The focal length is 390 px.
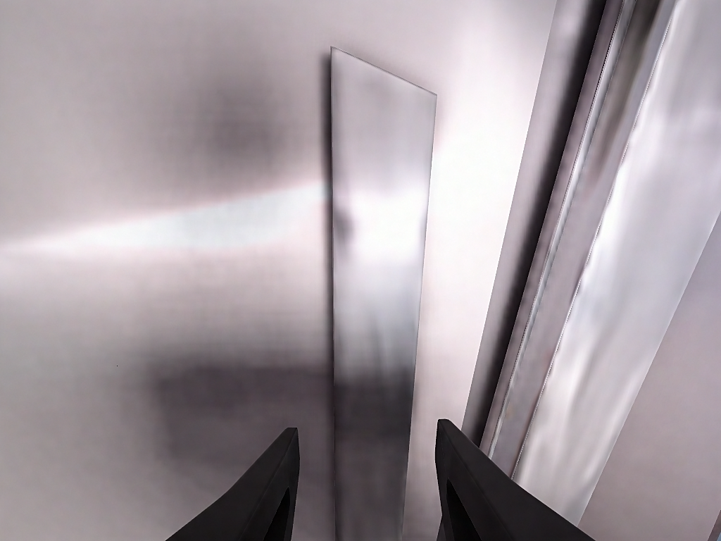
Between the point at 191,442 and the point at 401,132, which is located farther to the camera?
the point at 191,442

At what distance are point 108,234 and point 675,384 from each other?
0.181m

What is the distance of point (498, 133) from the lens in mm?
98

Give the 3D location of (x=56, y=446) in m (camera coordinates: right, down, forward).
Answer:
(-0.106, 0.061, 0.135)

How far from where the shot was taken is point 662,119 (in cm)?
7.8

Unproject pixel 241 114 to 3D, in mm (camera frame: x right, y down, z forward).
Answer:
(-30, -39, 97)

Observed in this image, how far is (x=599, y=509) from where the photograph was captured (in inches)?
5.79

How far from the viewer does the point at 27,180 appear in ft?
0.340

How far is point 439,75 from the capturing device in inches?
3.68

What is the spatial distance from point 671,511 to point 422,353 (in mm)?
121

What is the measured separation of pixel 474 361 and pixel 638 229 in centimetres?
5.8

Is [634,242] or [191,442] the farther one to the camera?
[191,442]

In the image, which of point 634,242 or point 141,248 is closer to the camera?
point 634,242

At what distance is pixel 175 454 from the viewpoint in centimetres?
13.6

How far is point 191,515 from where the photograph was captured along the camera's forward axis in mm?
146

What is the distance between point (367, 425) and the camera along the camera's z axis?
0.117m

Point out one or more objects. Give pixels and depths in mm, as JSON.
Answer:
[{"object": "mitred offcut", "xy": [377, 334], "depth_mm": 106}]

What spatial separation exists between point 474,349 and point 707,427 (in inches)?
3.54
